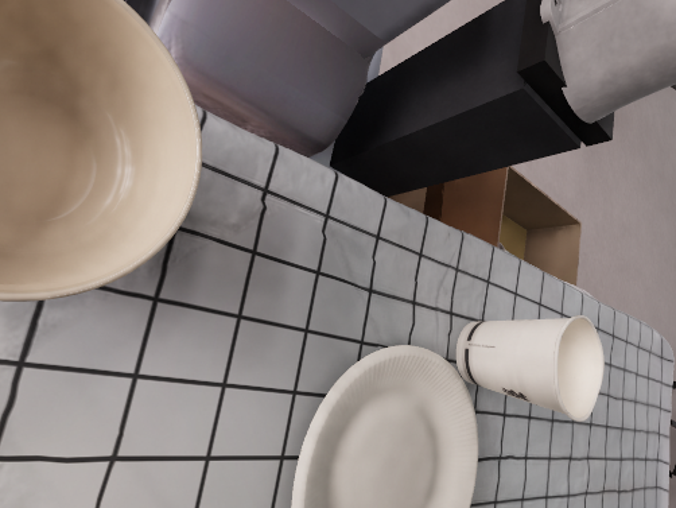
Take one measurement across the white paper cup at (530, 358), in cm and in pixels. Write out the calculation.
True size: about 6.2 cm
Endpoints: (516, 398), (545, 319)
Size in pixels = sqrt((545 - 516)^2 + (398 - 319)^2) = 84 px
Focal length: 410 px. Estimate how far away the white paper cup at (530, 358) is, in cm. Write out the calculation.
Depth = focal length * true size / size in pixels = 410 * 6.2 / 84 = 30.3 cm
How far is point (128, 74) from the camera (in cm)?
17.2
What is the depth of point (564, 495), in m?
0.434
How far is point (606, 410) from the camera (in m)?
0.507
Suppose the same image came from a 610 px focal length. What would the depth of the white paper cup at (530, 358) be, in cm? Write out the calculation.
Depth = focal length * true size / size in pixels = 610 * 6.2 / 84 = 45.0 cm
